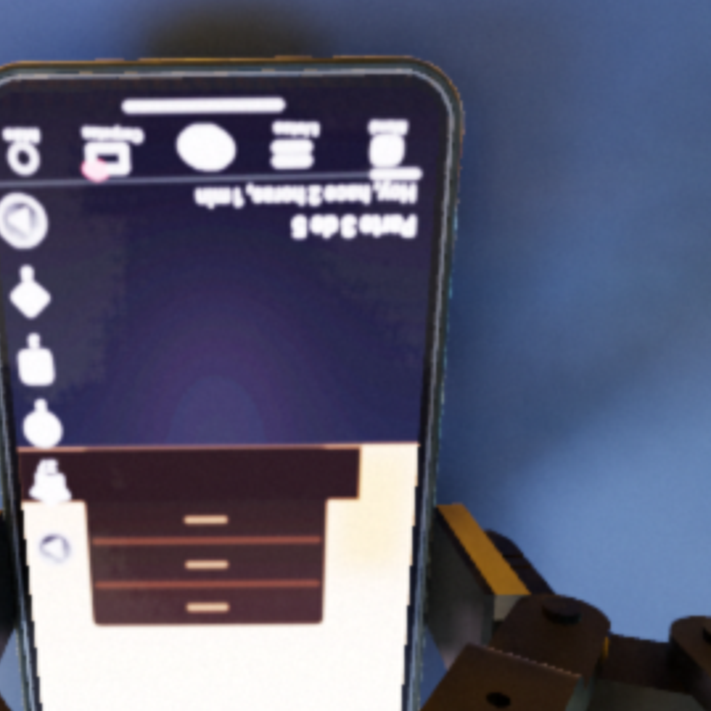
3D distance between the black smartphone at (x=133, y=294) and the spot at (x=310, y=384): 33 millimetres
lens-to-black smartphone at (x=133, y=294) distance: 123 millimetres
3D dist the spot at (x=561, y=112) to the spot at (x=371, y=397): 69 millimetres
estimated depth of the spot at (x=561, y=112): 161 millimetres
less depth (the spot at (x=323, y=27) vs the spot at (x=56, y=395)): the spot at (x=56, y=395)
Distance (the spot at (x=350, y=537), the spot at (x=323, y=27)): 93 millimetres
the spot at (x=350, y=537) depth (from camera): 139 millimetres
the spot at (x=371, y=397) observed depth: 134 millimetres
